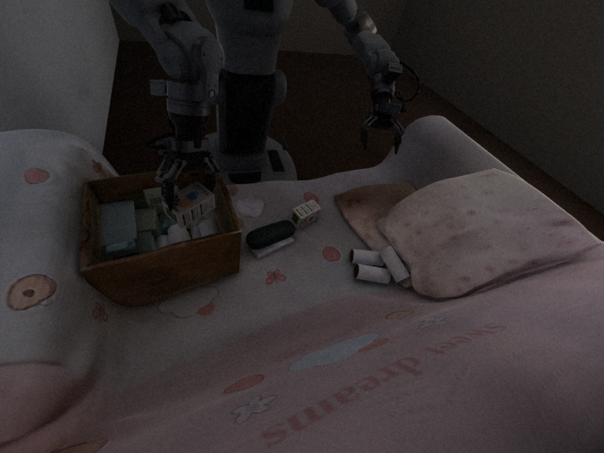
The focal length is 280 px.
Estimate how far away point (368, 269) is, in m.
0.812
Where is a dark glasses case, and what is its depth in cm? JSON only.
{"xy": [273, 236], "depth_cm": 81.7}
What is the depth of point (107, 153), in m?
1.602
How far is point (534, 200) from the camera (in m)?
0.740
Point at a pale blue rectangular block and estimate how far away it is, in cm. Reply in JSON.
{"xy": [118, 214], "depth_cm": 67.6}
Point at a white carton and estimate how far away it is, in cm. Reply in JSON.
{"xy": [192, 209], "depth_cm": 57.5}
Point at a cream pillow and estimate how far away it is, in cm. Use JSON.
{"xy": [498, 227], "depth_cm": 70.9}
